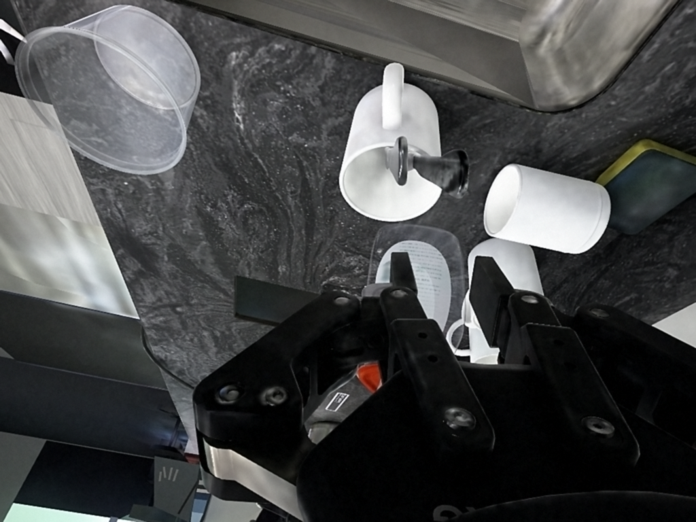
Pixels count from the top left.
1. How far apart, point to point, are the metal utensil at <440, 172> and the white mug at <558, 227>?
20.7 cm.
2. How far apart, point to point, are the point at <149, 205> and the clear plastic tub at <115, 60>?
18.8 cm.
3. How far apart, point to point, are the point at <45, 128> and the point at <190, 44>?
161.9 cm.
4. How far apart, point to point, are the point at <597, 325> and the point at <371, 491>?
8.5 cm.
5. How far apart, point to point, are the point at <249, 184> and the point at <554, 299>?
41.0 cm.
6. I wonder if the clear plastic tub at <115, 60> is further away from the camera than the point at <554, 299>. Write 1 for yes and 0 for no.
0
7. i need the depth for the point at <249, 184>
44.1 cm.
